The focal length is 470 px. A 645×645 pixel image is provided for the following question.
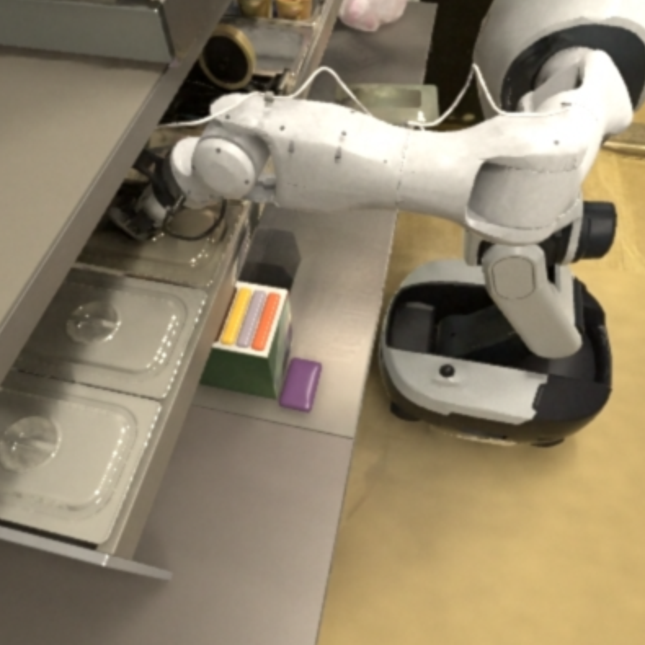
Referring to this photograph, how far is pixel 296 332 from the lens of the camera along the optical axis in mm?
912

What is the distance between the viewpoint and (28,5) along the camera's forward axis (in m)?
0.416

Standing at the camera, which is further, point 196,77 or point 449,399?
point 449,399

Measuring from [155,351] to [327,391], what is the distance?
34.1cm

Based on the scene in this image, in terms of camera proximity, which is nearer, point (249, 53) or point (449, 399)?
point (249, 53)

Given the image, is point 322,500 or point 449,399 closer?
point 322,500

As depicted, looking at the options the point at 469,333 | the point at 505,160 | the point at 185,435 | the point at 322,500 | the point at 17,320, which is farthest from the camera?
the point at 469,333

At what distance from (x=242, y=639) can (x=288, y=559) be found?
122mm

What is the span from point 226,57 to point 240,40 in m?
0.044

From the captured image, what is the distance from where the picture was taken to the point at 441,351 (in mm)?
1664

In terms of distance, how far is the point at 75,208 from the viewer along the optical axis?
0.353 m

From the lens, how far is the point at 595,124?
0.562 meters

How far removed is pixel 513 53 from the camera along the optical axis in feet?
2.531

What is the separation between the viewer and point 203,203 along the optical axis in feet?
1.942

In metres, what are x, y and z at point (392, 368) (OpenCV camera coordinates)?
(0.231, 0.153, 1.562)

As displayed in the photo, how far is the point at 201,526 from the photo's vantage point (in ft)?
2.356

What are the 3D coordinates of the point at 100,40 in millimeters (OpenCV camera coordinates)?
(-195, -247, 428)

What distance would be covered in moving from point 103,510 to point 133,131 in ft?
1.266

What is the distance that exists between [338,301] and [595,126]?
51.0cm

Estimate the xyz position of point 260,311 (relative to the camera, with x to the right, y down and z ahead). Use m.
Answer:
(-0.097, -0.017, 0.742)

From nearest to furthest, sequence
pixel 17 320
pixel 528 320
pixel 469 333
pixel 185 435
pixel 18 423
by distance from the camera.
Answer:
pixel 17 320 → pixel 18 423 → pixel 185 435 → pixel 528 320 → pixel 469 333

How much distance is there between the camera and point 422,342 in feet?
5.544

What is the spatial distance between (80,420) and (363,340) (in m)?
0.514
